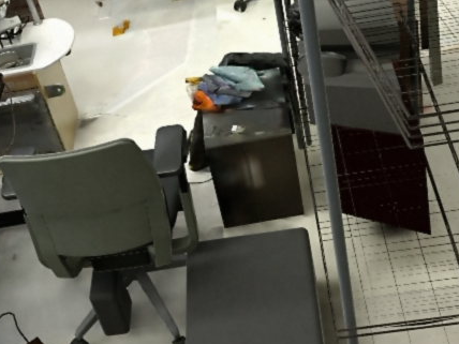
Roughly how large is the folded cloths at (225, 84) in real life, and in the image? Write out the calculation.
Actual size ≈ 29.8 cm
Opposite edges: (188, 97), (257, 74)
Apparent size = √((257 − 188)² + (97 − 74)²) = 73 px
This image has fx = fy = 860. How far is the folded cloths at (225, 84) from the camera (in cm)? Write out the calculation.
Depth = focal length × actual size / apparent size = 860 × 29.8 / 73 = 351.1 cm
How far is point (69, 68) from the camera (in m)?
4.628
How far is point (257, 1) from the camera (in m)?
4.822
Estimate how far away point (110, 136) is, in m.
4.113
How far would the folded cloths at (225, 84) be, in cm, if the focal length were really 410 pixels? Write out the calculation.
Depth = focal length × actual size / apparent size = 410 × 29.8 / 73 = 167.4 cm
